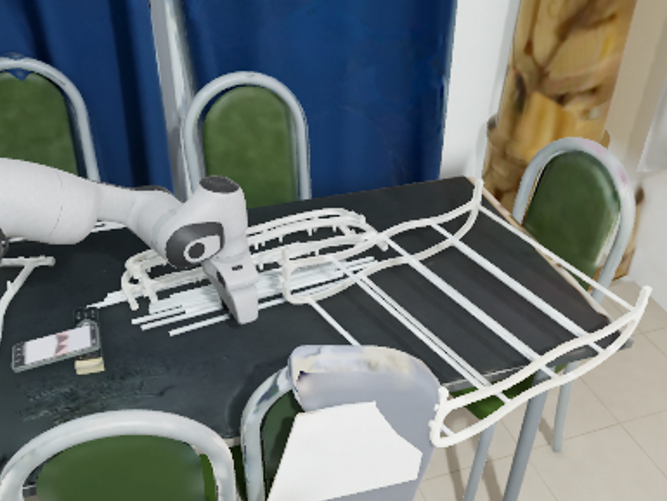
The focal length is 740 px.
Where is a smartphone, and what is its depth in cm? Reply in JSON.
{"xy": [82, 340], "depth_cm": 138.6}
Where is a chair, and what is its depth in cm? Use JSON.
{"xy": [122, 484], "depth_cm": 107.4}
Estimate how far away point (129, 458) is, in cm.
103.6
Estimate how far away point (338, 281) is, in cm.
159.6
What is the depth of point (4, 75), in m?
1.927
